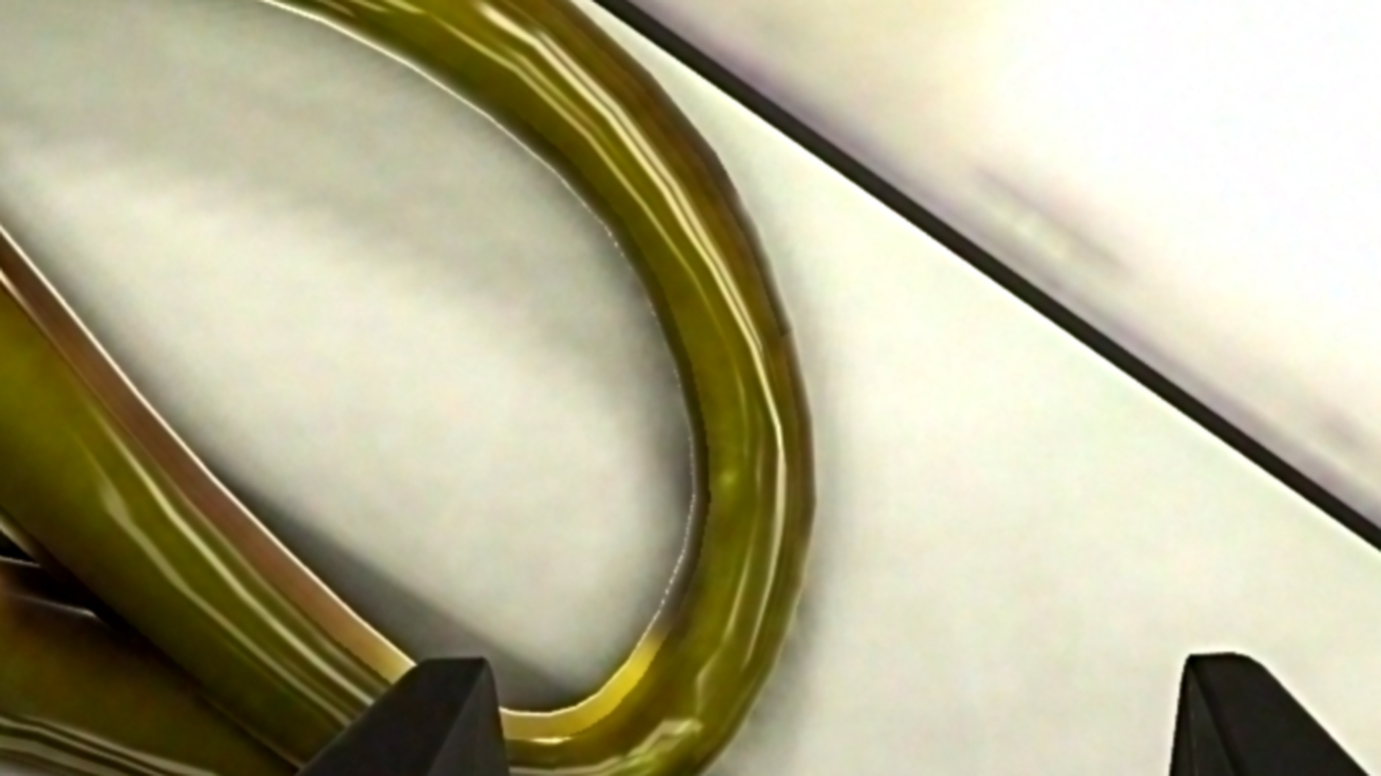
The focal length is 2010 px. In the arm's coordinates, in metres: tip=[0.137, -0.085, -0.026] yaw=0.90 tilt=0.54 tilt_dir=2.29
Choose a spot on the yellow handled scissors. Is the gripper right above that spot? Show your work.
Yellow handled scissors: pixel (453, 9)
Spot straight below the gripper: (779, 580)
Error right in the image ≈ -0.020 m
Error up in the image ≈ 0.039 m
Image right, in the arm's axes = (cos(yaw), sin(yaw)) = (cos(0.90), sin(0.90)) = (0.622, 0.783)
Image up, in the arm's axes = (-sin(yaw), cos(yaw)) = (-0.783, 0.622)
Move = error right × image right + error up × image up = -0.020 × (0.622, 0.783) + 0.039 × (-0.783, 0.622) = (-0.043, 0.009) m
Goal = tip + move = (0.137, -0.085) + (-0.043, 0.009) = (0.094, -0.076) m
Distance to move = √((-0.043)² + 0.009²) = 0.044 m
Lined up (within 0.02 m)? 0.044 ≥ 0.02, so no
